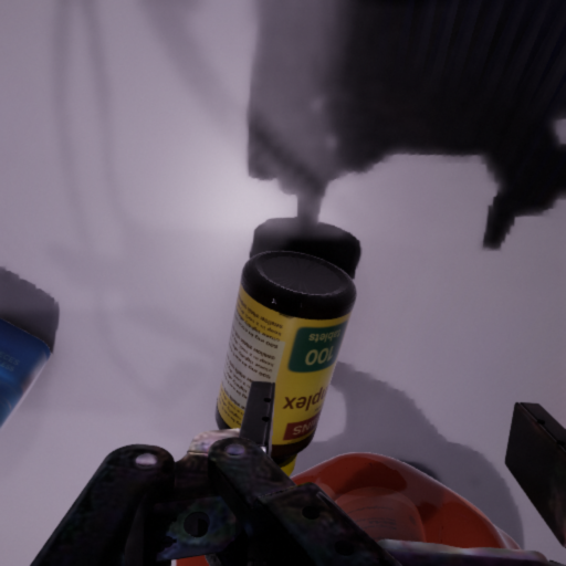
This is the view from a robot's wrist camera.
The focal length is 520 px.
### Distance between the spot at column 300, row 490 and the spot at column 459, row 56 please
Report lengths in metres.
approximately 0.179 m

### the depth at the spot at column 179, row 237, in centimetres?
approximately 24.1 cm

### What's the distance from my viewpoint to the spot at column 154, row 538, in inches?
approximately 4.1 in

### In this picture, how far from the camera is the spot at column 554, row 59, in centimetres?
approximately 20.2 cm

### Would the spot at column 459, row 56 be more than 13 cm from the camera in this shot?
yes

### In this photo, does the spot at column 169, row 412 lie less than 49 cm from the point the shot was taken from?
yes

